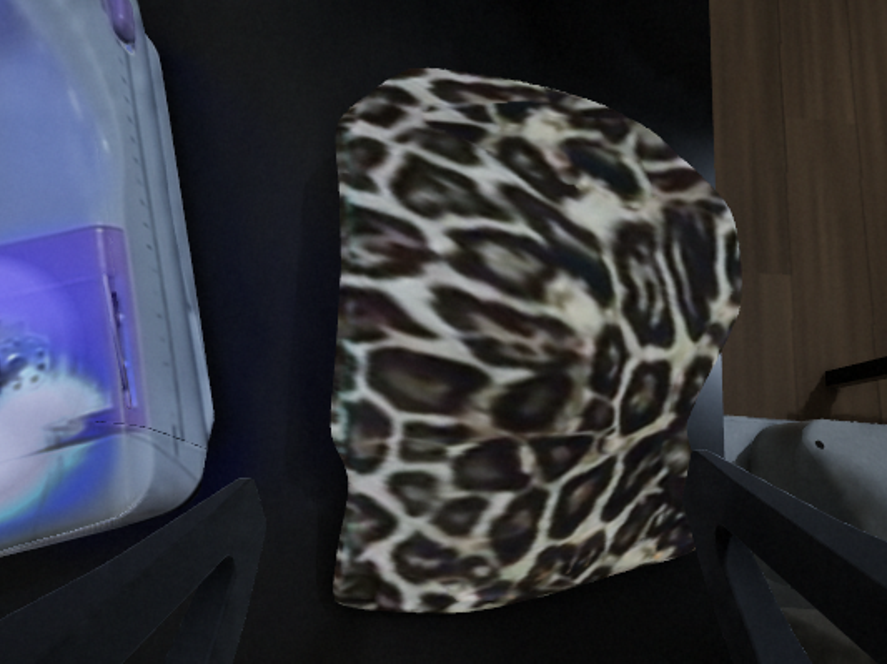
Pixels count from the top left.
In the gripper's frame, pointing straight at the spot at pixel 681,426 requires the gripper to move down.
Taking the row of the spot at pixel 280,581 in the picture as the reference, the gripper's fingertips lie above it.
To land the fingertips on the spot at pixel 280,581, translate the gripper 8.7 centimeters left, 13.2 centimeters down and 8.3 centimeters forward.
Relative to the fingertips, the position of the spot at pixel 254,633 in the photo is lower.
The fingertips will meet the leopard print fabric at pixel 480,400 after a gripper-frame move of 0.3 centimeters right, 3.6 centimeters down and 8.3 centimeters forward.
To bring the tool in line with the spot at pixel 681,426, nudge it right.
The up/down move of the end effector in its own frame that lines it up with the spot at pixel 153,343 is 2.2 centimeters down.
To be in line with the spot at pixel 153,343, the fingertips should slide 12.4 centimeters left.
